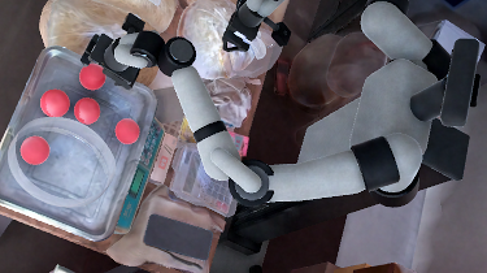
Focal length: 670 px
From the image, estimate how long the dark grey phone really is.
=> About 0.5 feet
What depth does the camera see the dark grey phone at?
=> About 5.1 feet
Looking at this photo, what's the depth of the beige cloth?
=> About 5.3 feet
